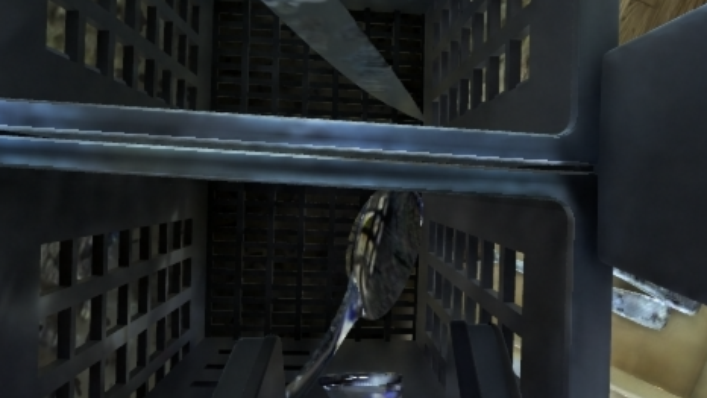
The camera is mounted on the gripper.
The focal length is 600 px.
Which is the more distant of the silver utensil @ (398, 224) and the spot at pixel (116, 388)? Answer: the silver utensil @ (398, 224)
How far is the spot at pixel (401, 321) from the silver utensil @ (398, 224)? Answer: 0.042 m
What distance is there between the spot at pixel (449, 119) and the spot at pixel (8, 76)? Answer: 0.116 m
Is the spot at pixel (8, 76) nearer to the point the photo was taken from than the spot at pixel (449, 119)? (yes/no) Answer: yes
